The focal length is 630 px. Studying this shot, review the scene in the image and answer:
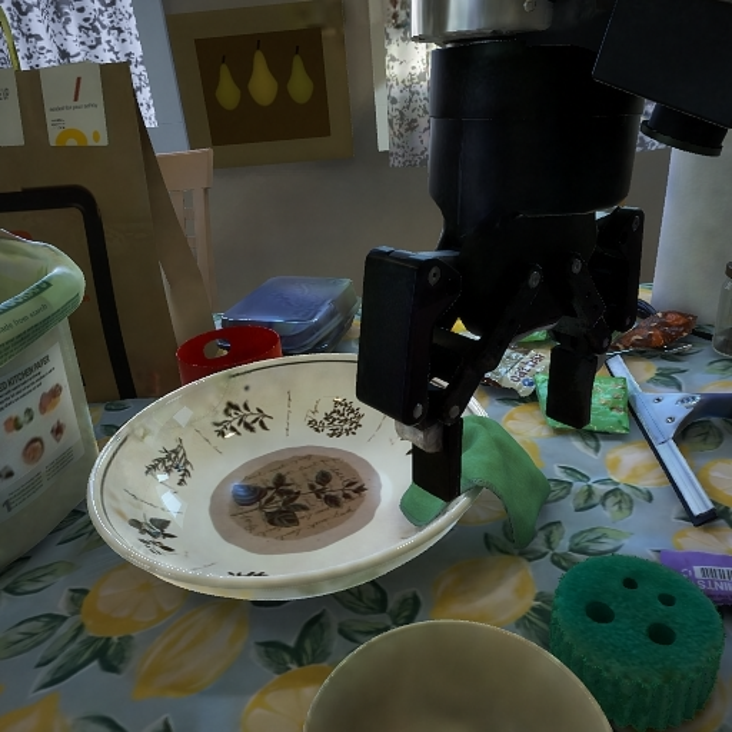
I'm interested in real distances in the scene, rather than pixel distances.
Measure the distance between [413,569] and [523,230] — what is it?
0.323 metres

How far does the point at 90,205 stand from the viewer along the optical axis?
68.9 cm

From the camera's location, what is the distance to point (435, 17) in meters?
0.200

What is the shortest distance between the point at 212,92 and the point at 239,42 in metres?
0.153

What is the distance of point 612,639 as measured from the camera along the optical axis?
36.5 centimetres

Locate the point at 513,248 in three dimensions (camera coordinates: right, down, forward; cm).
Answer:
(5.4, -4.3, 23.2)

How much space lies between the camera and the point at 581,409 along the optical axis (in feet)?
0.991

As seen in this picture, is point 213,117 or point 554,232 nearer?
point 554,232

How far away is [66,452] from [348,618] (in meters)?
0.292

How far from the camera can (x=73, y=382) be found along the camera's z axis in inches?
22.11

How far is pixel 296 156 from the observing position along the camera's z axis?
183.8 cm

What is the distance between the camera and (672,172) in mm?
799

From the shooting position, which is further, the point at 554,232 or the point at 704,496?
the point at 704,496

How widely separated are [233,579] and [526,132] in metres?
0.307

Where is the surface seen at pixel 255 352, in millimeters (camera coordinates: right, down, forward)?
(-138, -17, 785)

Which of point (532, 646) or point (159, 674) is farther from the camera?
point (159, 674)

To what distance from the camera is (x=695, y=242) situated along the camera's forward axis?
797mm
